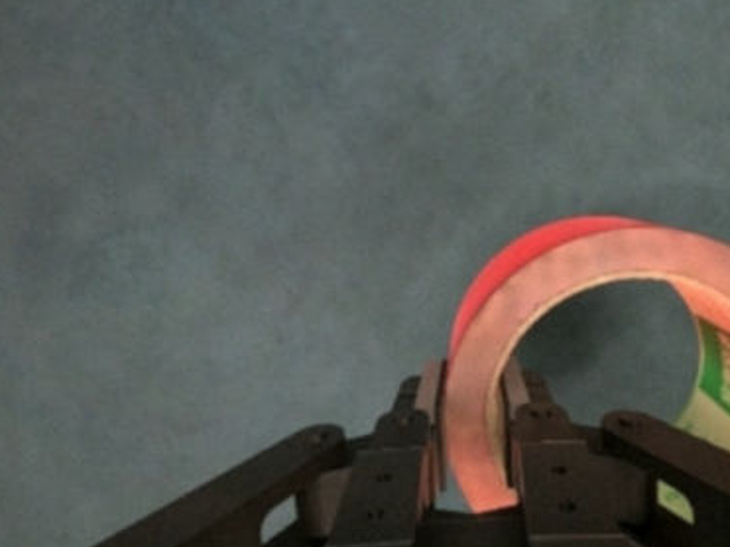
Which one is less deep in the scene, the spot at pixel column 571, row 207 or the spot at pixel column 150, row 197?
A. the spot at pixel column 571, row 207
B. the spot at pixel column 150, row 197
A. the spot at pixel column 571, row 207
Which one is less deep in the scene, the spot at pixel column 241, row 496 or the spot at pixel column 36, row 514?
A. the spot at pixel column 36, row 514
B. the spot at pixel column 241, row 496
B. the spot at pixel column 241, row 496
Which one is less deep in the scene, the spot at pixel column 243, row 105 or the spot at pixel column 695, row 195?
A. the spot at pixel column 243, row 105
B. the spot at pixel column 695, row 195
B. the spot at pixel column 695, row 195
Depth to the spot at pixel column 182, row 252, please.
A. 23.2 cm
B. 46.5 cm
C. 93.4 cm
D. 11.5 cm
A. 23.2 cm
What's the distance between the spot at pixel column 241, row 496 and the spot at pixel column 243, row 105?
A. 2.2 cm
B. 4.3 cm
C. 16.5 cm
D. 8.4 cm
C. 16.5 cm
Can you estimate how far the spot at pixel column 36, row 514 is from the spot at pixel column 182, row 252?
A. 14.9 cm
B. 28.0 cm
A. 14.9 cm
